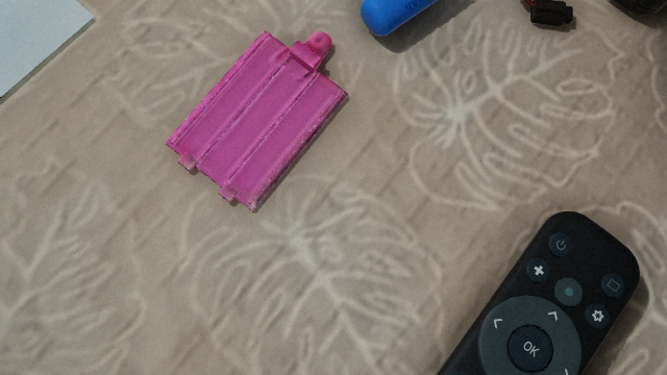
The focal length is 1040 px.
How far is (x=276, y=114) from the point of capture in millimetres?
355

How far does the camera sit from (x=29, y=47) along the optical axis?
0.349 meters

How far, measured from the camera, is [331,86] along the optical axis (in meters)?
0.361

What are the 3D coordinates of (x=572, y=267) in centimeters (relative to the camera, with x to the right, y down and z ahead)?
(7.9, 2.6, 34.3)

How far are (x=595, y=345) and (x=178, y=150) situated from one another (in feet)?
0.494

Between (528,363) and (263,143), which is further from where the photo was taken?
(263,143)

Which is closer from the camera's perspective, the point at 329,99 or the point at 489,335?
the point at 489,335

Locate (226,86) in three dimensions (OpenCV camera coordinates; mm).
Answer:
(-36, -34, 355)

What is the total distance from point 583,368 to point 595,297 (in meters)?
0.024

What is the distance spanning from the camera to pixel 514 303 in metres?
0.335

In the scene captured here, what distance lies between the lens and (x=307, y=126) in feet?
1.167

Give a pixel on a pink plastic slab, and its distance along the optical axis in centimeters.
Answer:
[215,141], 34.8 centimeters

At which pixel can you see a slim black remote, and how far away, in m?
(559, 318), 0.336 m

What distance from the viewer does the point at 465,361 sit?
1.076 ft

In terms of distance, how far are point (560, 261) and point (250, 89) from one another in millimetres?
119

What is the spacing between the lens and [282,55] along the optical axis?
1.187 feet

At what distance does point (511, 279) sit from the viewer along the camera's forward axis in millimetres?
339
